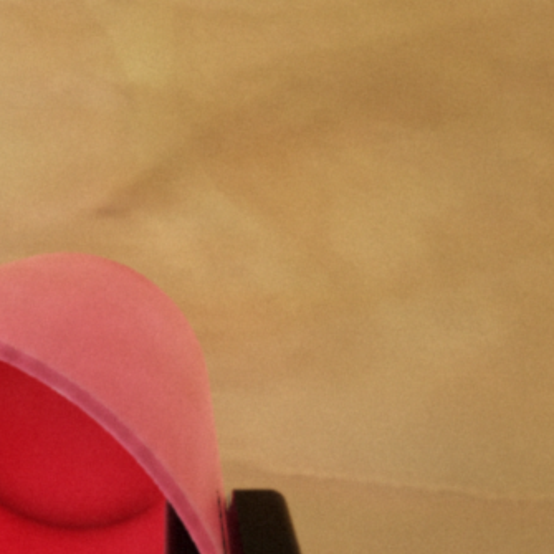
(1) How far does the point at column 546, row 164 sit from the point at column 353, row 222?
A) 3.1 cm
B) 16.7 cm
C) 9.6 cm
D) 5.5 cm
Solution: D
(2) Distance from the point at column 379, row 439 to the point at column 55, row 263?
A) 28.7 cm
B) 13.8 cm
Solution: B
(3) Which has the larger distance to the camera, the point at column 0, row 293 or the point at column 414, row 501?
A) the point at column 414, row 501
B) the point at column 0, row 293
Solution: A
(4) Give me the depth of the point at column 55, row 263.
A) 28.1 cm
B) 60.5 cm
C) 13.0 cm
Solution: C
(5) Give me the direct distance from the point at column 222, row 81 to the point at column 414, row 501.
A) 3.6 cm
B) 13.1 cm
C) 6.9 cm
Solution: B
